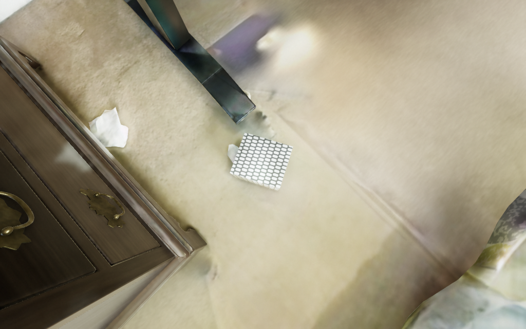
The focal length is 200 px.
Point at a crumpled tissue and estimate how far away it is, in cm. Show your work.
Pixel: (101, 128)
Endpoints: (100, 115), (119, 146)
Size in pixels = sqrt((119 - 100)^2 + (146 - 115)^2) = 36 px
Real size ≈ 11.2 cm
Distance from the camera = focal length * real size / size in pixels = 200 * 11.2 / 36 = 62.2 cm
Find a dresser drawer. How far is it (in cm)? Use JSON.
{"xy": [108, 227], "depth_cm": 34.7}
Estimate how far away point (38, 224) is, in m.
0.26
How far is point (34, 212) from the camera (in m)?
0.27
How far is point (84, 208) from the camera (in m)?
0.34
